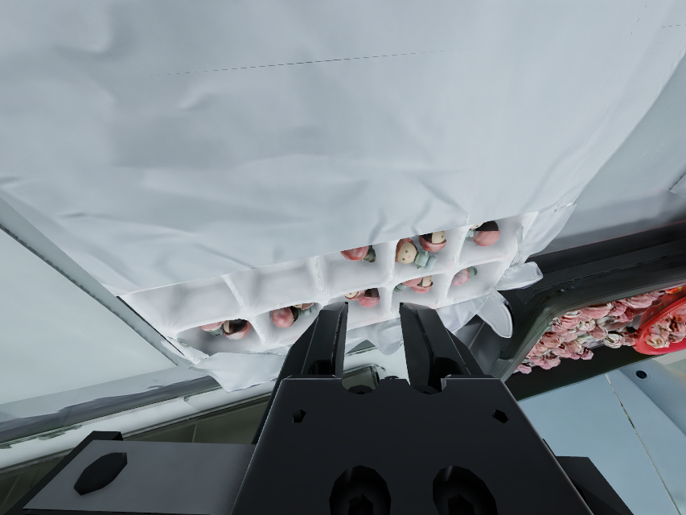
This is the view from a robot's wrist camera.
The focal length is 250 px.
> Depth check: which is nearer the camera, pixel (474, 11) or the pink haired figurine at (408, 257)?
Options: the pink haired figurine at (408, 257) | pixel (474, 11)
pixel (474, 11)
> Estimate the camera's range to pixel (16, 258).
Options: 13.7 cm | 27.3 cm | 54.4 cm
13.7 cm
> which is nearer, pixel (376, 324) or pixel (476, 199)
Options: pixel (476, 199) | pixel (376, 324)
pixel (476, 199)
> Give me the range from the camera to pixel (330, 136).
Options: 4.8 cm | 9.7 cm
9.7 cm
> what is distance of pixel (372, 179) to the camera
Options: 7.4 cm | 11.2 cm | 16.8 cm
11.2 cm
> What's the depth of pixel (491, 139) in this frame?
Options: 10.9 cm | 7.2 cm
10.9 cm
